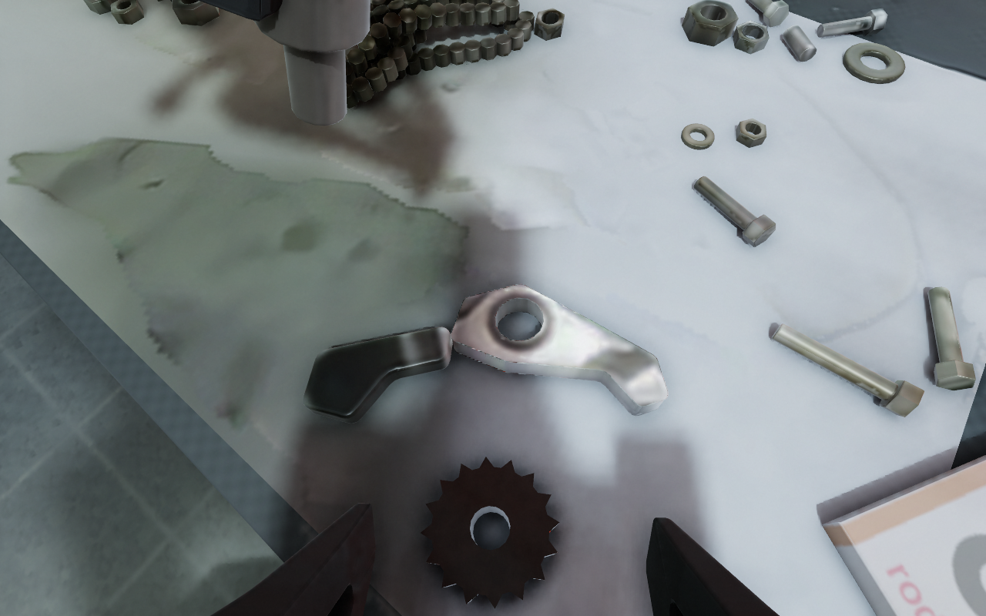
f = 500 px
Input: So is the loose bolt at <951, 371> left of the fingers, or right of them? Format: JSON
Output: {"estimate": "right"}
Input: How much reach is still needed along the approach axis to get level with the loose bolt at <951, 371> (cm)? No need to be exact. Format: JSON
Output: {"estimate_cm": 5}
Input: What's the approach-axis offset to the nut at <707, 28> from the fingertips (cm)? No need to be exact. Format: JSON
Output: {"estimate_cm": 16}
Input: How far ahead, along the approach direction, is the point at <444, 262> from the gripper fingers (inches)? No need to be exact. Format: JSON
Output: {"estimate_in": 3}
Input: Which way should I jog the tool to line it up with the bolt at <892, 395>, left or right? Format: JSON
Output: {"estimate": "right"}
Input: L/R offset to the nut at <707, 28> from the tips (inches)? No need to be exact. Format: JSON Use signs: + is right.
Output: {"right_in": 3}
